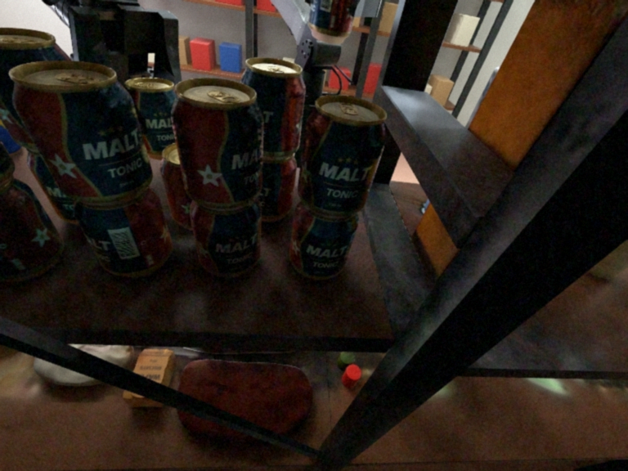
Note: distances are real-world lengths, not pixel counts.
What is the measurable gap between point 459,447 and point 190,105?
84.4cm

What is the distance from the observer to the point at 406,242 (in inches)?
14.85

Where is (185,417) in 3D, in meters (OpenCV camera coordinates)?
(-0.264, 0.373, 0.574)

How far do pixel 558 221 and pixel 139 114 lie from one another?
0.414 m

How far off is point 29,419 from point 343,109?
842 mm

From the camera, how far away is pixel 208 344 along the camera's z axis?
26.3cm

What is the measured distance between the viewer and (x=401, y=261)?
0.349 metres

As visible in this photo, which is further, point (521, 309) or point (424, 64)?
point (424, 64)

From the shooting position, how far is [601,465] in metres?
0.939

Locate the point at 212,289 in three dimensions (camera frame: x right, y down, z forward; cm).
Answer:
(-10.4, 5.4, 28.5)

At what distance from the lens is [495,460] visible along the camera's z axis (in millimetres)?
635

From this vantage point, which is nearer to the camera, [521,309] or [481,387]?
[521,309]

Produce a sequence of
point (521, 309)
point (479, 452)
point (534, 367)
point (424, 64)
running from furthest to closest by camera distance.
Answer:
point (479, 452) → point (424, 64) → point (534, 367) → point (521, 309)

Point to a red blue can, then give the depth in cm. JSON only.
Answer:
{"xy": [325, 237], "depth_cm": 25.6}

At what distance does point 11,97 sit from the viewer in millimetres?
219

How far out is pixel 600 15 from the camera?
0.178m

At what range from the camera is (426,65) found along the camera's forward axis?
0.362 metres

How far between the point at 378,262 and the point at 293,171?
0.153 meters
